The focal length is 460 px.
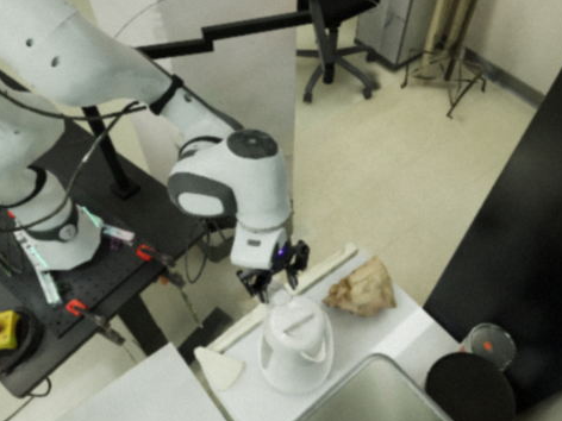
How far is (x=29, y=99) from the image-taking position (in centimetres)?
86.7

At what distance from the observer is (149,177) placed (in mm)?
1350

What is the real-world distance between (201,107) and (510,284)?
0.620 meters

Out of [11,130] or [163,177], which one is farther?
[163,177]

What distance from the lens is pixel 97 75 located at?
58.7cm

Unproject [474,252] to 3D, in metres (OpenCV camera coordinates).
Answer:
(0.365, 0.080, 0.844)

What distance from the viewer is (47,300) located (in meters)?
1.102

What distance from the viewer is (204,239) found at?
2.040 metres

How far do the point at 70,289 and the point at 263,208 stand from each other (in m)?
0.682

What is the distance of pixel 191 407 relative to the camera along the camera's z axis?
1.057 meters

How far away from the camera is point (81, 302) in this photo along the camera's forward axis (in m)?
1.097

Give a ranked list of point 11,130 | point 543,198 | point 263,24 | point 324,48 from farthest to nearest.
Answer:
point 263,24 > point 324,48 > point 11,130 > point 543,198

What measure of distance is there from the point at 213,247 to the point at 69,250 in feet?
3.233

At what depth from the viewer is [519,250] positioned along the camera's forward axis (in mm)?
751

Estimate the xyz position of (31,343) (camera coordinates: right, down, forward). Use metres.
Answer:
(-0.565, 0.303, 1.051)

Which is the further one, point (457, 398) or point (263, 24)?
point (263, 24)

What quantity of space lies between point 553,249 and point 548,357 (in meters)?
0.261

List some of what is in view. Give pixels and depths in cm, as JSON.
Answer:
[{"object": "crumpled brown paper bag", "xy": [372, 288], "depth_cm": 102.2}, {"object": "white electric kettle", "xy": [288, 322], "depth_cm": 81.1}]
